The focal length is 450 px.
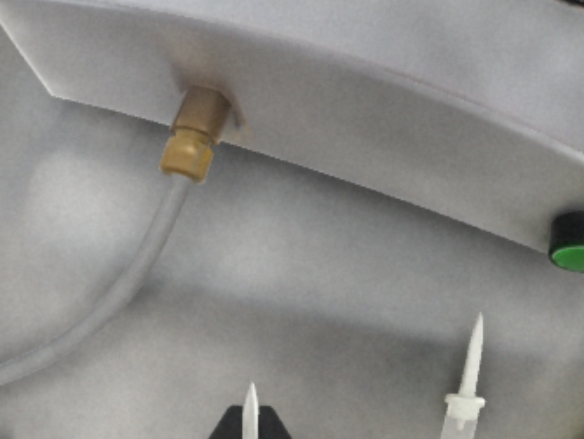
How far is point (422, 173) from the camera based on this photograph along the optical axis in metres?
0.131

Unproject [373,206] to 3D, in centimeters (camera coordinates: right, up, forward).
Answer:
(3.0, 0.5, 16.2)

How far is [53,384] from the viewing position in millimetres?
137

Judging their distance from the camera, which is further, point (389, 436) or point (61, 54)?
point (389, 436)

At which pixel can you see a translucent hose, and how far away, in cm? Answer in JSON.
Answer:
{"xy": [145, 260], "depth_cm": 11.3}

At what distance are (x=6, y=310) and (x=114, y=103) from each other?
8.8cm

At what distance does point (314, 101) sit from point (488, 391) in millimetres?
124

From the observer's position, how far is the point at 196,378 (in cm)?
14.3

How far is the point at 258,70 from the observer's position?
0.103 metres

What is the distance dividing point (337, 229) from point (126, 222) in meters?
0.076

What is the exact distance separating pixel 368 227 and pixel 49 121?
0.431 ft

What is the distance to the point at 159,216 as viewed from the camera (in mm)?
112

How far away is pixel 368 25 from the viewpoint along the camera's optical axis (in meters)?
0.087

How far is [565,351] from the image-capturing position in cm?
15.6

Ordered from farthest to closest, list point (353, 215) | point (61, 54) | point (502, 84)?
point (353, 215) → point (61, 54) → point (502, 84)

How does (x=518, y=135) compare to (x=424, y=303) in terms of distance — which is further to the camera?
(x=424, y=303)

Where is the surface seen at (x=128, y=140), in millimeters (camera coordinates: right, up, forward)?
(-62, 30, 159)

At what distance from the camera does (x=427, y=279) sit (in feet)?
0.517
